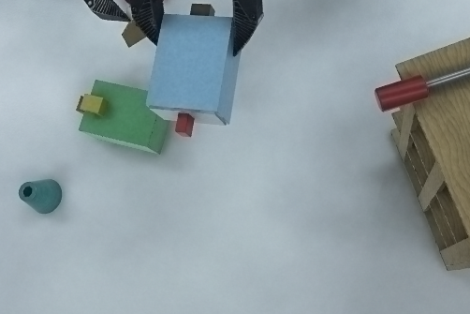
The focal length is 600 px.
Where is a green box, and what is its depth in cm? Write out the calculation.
Location: (120, 115)
Edge pixels: (78, 104), (168, 126)
Apparent span = √((168 − 78)² + (126 − 104)²) = 93 px
True span ≈ 12.5 cm
Distance from the camera = focal length × true span ÷ apparent span = 600 × 12.5 ÷ 93 = 80.6 cm
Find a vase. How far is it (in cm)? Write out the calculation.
Location: (45, 190)
Edge pixels: (19, 196), (61, 196)
Apparent span = 61 − 19 = 42 px
True span ≈ 5.9 cm
Distance from the camera = focal length × true span ÷ apparent span = 600 × 5.9 ÷ 42 = 84.3 cm
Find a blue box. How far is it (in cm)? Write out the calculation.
Location: (208, 67)
Edge pixels: (183, 136), (206, 3)
Apparent span = √((206 − 183)² + (136 − 3)²) = 135 px
True span ≈ 14.7 cm
Distance from the camera = focal length × true span ÷ apparent span = 600 × 14.7 ÷ 135 = 65.3 cm
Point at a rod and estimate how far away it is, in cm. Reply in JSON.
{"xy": [414, 84], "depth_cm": 50.9}
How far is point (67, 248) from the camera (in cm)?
83.2
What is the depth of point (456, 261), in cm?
61.3
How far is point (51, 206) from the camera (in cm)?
84.3
